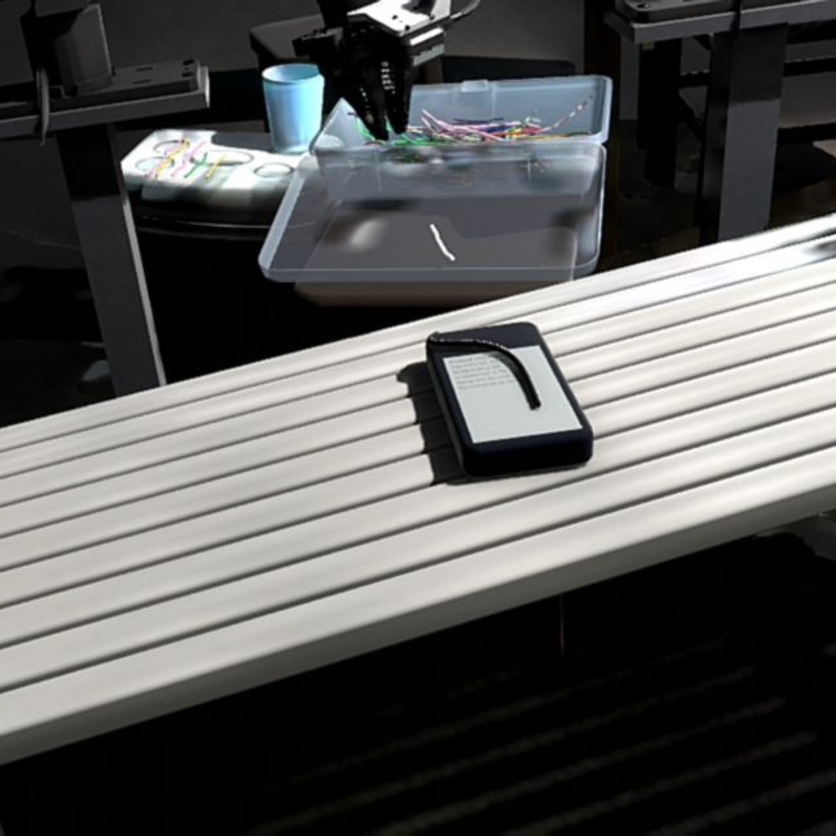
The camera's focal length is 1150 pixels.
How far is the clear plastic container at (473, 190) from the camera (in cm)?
102.9
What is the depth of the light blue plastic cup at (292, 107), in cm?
141.1
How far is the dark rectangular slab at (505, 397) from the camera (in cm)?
69.4
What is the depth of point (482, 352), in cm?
72.1
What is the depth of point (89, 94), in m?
0.894
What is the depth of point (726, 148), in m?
0.947
